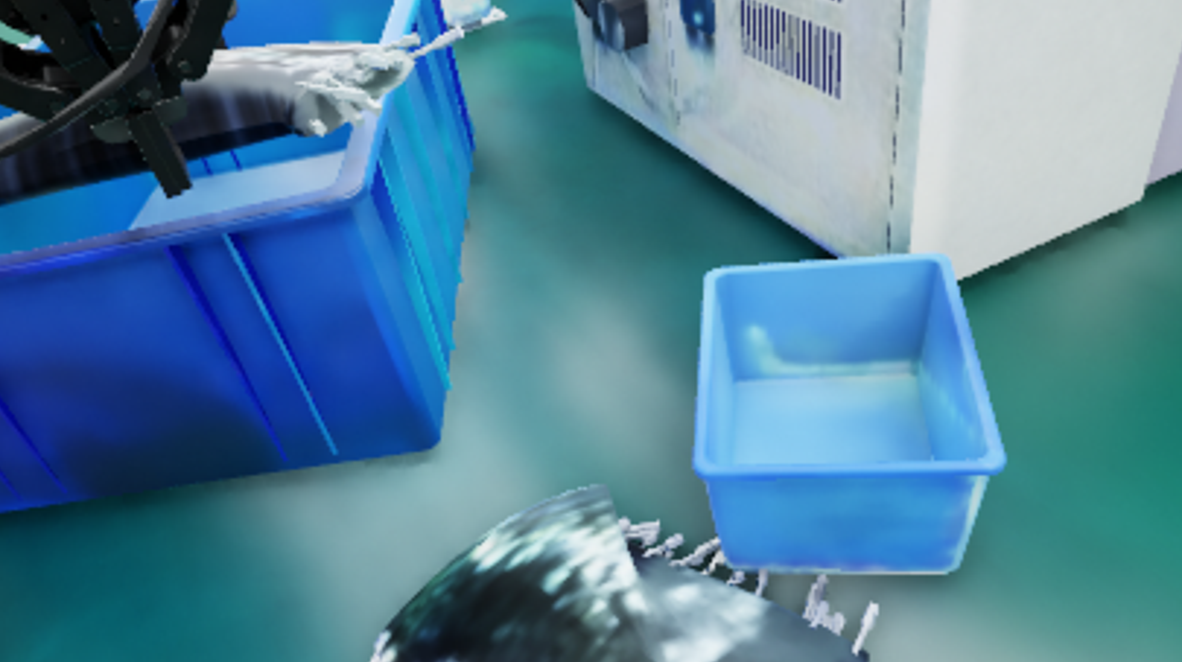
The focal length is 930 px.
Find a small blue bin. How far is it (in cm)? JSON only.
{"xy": [839, 354], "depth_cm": 49.7}
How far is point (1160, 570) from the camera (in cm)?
39.1
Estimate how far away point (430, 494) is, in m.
0.514
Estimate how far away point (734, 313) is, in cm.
49.3
